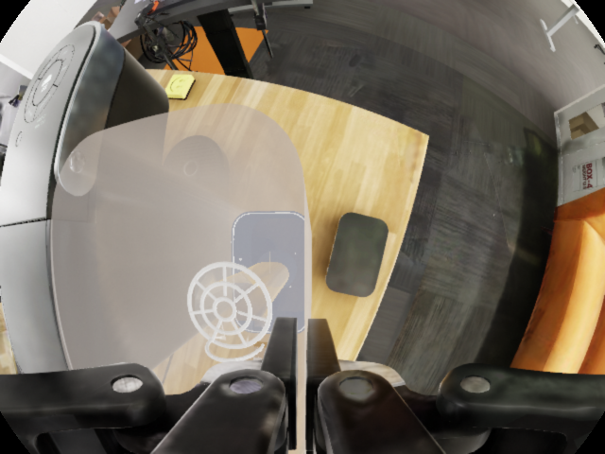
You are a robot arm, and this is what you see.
the water reservoir lid at x=346, y=276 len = 4.6 inches
the water reservoir lid at x=346, y=276 width across = 3.0 inches
camera range to the yellow smiley face block at x=175, y=92 = 15.1 inches
distance from the yellow smiley face block at x=175, y=92 to the water reservoir lid at x=346, y=276 = 18.1 inches
